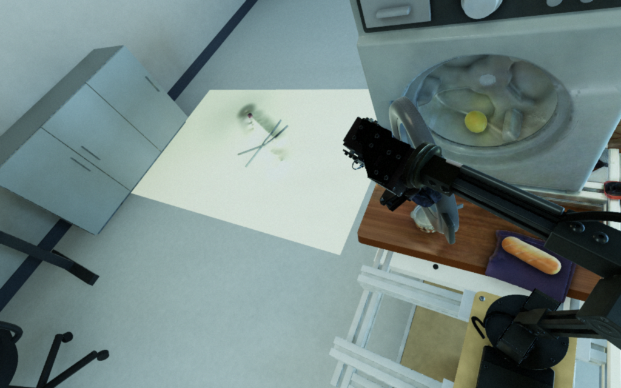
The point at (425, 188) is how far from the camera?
Approximately 429 mm.
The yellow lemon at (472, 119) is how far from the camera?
Approximately 676 mm.
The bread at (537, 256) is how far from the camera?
Approximately 581 mm.
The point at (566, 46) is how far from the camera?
Approximately 417 mm.
